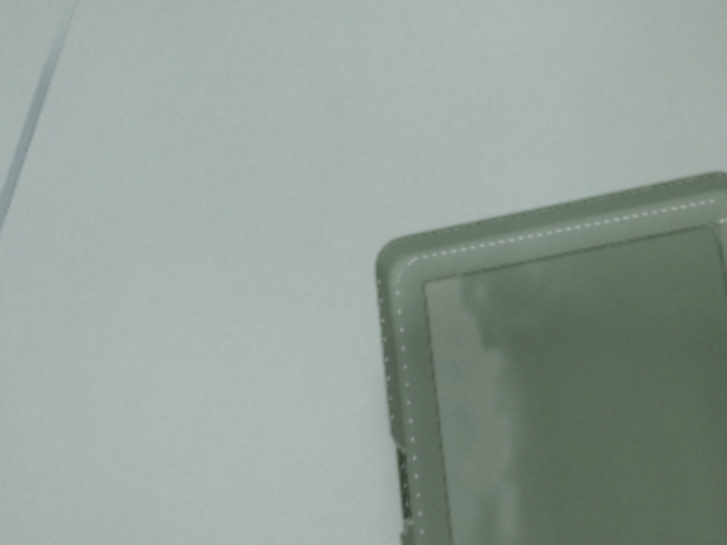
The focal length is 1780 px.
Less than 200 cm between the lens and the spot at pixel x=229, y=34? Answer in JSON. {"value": true}
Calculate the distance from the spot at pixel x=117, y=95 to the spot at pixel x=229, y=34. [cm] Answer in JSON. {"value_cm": 4.5}
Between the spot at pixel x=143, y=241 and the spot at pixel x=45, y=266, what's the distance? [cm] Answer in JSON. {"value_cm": 3.5}
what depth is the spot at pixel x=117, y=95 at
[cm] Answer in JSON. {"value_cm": 64.0}
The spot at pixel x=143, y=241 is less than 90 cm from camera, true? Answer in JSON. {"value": true}
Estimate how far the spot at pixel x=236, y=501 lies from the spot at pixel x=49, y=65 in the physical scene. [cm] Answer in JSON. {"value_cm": 18.3}
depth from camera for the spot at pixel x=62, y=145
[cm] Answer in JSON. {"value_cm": 63.6}
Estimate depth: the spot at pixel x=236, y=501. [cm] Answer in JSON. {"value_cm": 57.0}
